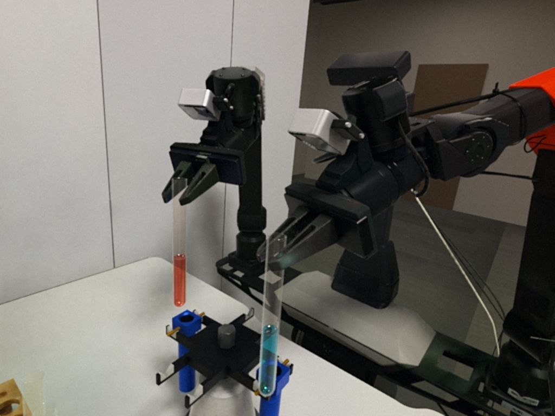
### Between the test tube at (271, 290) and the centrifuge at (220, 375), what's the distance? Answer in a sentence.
The estimated distance from the centrifuge at (220, 375) to the test tube at (271, 290) is 6.2 inches.

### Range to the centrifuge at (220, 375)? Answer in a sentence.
Relative to the camera, the centrifuge at (220, 375) sits at a depth of 15.0 inches.

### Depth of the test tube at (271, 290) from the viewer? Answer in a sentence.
The test tube at (271, 290) is at a depth of 11.8 inches.

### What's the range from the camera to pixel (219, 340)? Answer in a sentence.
The estimated depth of pixel (219, 340) from the camera is 16.4 inches.

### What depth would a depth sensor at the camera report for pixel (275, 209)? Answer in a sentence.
The z-distance from the camera to pixel (275, 209) is 55.8 inches.

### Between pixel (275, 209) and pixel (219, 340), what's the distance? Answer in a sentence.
A straight line from pixel (275, 209) to pixel (219, 340) would be 40.0 inches long.

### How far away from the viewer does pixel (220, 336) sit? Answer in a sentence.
From where the picture was taken, pixel (220, 336) is about 16.2 inches away.

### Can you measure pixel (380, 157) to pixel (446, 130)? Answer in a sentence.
From pixel (380, 157) to pixel (446, 130) it is 3.2 inches.

